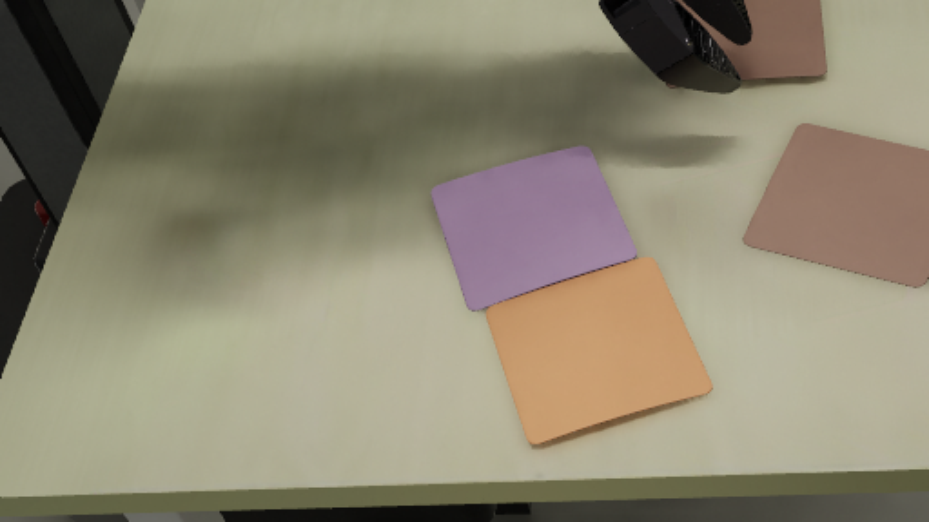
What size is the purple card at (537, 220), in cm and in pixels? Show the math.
Actual size ~ 10.0 cm
Edge pixels: (448, 250), (613, 196)
Apparent size = sqrt((613 - 448)**2 + (250 - 196)**2) = 174 px
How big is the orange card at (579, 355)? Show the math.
Actual size ~ 9.9 cm
Edge pixels: (506, 380), (683, 321)
Apparent size = sqrt((683 - 506)**2 + (380 - 321)**2) = 187 px
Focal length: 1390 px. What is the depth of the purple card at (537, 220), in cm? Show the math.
Depth = focal length * actual size / apparent size = 1390 * 10.0 / 174 = 79.9 cm
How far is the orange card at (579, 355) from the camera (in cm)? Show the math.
Depth = focal length * actual size / apparent size = 1390 * 9.9 / 187 = 73.6 cm
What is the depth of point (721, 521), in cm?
148.5
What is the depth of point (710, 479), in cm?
67.6
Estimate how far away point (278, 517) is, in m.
1.286
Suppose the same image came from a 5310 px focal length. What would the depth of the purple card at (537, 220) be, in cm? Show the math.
Depth = focal length * actual size / apparent size = 5310 * 10.0 / 174 = 305.2 cm
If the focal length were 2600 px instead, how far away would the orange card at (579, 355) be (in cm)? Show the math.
Depth = focal length * actual size / apparent size = 2600 * 9.9 / 187 = 137.6 cm
